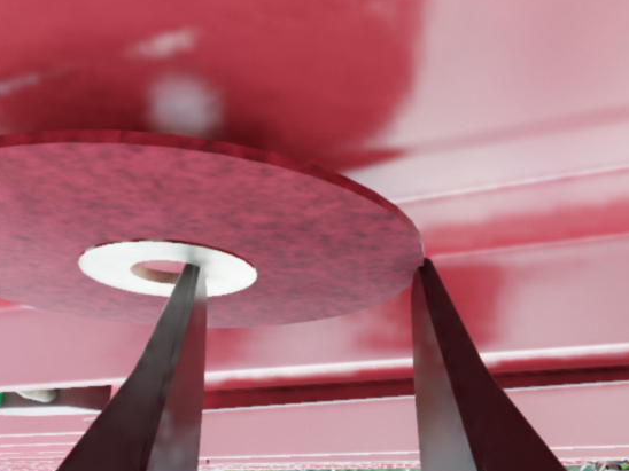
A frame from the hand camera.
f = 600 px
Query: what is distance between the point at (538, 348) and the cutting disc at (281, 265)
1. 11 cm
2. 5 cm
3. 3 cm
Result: 1
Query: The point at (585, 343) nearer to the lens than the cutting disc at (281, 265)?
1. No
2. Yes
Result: 1
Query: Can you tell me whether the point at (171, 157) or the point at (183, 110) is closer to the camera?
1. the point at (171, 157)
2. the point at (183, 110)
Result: 1
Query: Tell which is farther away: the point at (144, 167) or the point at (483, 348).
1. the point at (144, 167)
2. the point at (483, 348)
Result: 2
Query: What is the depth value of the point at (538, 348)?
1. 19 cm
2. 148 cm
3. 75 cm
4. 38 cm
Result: 1
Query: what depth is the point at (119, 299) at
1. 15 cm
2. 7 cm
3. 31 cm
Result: 1
